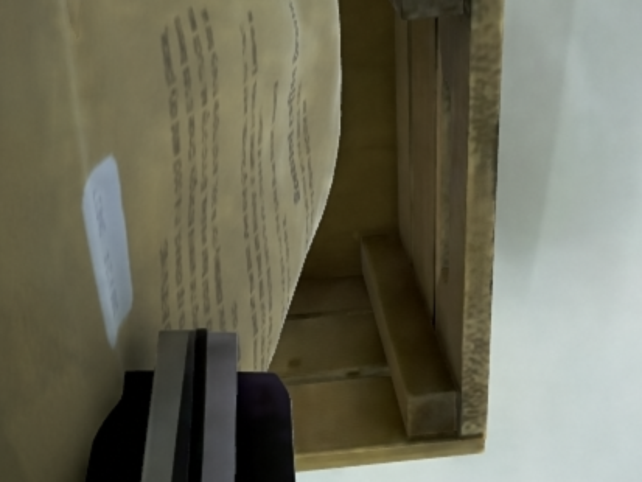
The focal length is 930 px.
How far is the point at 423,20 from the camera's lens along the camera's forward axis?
37.6 cm

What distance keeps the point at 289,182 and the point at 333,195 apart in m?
0.287

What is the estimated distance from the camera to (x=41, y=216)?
9.8 centimetres

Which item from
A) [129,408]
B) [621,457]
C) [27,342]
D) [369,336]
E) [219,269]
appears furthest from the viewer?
[621,457]

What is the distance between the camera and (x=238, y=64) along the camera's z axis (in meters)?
0.148

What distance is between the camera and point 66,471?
108 millimetres

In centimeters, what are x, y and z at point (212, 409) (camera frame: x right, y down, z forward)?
(-1.3, 2.0, 11.4)

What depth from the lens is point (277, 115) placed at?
0.176 m

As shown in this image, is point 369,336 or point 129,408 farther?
point 369,336

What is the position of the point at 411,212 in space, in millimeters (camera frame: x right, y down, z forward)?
(43, -14, 452)

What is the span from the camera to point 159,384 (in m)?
0.117

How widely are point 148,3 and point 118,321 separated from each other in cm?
4.2

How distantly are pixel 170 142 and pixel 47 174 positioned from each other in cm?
3.2

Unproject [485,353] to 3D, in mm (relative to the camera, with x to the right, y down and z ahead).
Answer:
(63, 43, 373)

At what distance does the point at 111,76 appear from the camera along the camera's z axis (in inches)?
4.35

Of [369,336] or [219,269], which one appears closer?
[219,269]

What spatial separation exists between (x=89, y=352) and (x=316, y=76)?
10.8cm

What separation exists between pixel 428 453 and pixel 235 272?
25.1 cm

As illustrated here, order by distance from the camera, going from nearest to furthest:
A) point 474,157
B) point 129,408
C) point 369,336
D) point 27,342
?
1. point 27,342
2. point 129,408
3. point 474,157
4. point 369,336

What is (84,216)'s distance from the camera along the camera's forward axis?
0.106 metres

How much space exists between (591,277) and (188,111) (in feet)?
1.421

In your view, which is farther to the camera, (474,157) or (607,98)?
(607,98)

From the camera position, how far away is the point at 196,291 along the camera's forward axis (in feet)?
0.490
